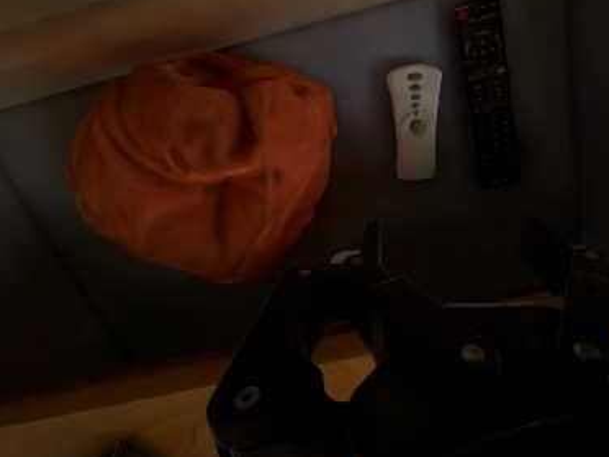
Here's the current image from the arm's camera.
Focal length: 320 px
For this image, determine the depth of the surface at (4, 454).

34.2cm.

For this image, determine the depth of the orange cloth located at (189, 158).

27.8cm.

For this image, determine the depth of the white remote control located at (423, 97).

31.5cm.

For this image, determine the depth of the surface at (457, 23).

28.5cm.

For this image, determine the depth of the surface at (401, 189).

39.5cm.

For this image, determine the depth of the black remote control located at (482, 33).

27.9cm.

